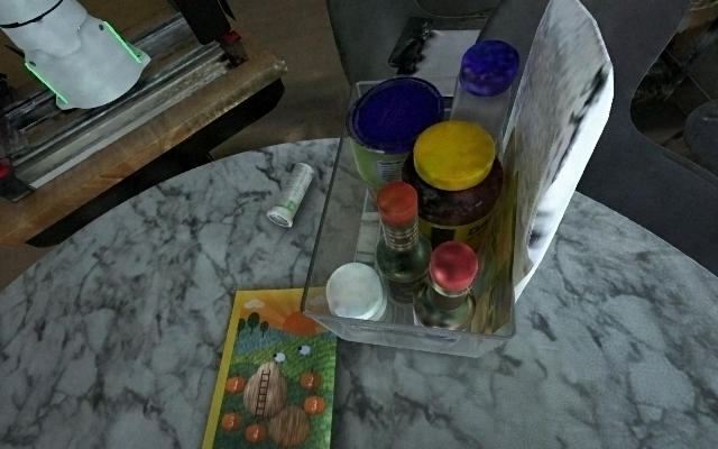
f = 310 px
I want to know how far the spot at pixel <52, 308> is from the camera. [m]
0.416 meters

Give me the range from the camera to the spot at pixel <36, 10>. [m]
0.461 meters

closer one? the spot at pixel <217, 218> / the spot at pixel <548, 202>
The spot at pixel <548, 202>

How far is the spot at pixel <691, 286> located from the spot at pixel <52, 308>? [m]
0.739 meters

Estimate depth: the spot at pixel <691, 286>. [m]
0.304 meters

